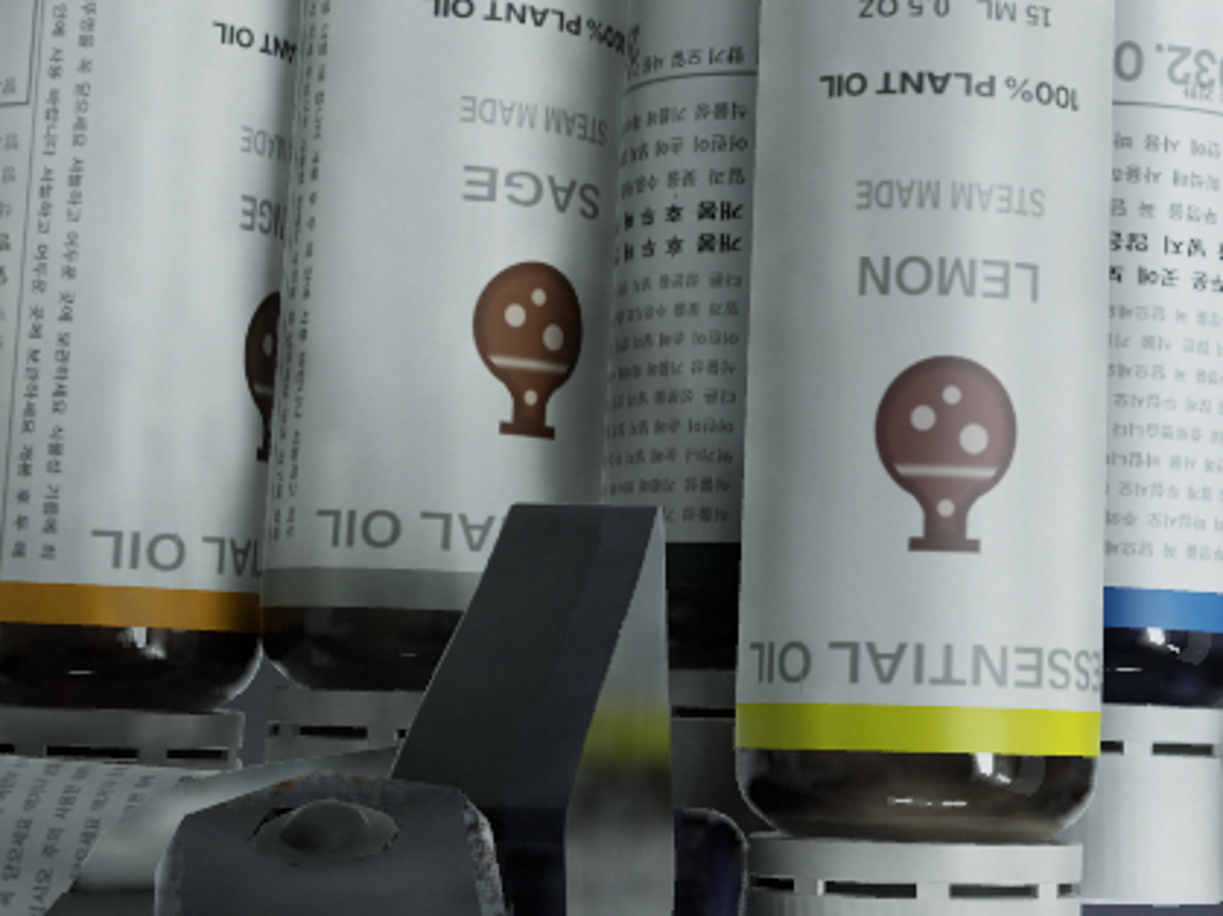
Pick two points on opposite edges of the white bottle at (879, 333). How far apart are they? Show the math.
True size: about 2.3 cm
Edge pixels: (750, 330), (1108, 339)
Apparent size = sqrt((1108 - 750)^2 + (339 - 330)^2) = 358 px
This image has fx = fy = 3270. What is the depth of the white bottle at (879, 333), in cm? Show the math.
Distance from the camera = focal length * true size / apparent size = 3270 * 2.3 / 358 = 21.0 cm
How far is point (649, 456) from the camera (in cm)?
22.8
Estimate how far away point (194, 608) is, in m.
0.226
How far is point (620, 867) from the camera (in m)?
0.141
